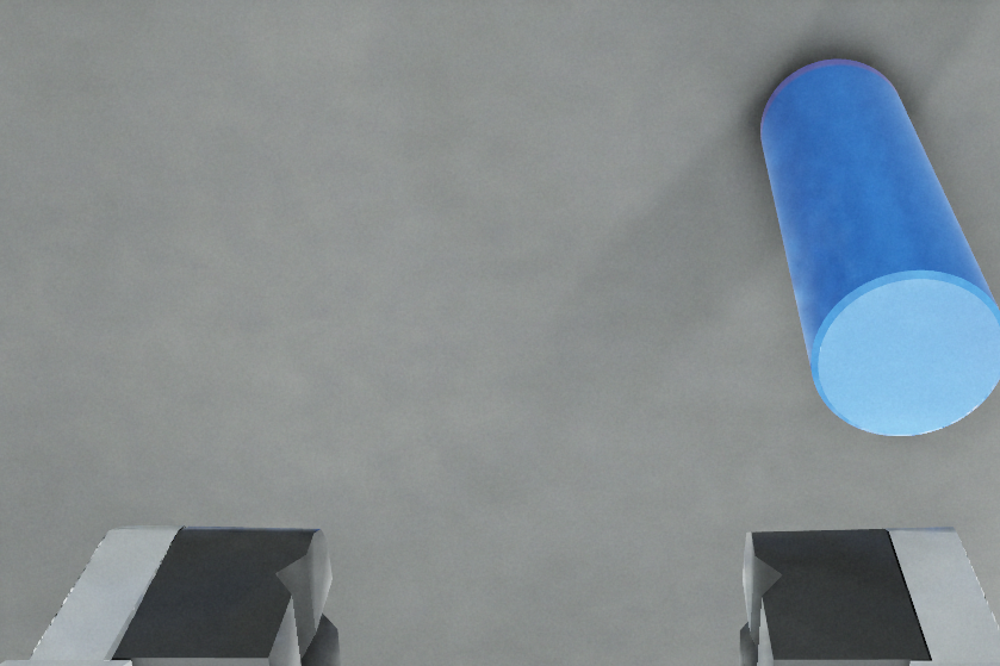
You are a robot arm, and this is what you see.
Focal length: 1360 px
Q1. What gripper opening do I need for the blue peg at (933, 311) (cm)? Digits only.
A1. 1.6

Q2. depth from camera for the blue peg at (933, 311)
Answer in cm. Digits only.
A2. 10.9

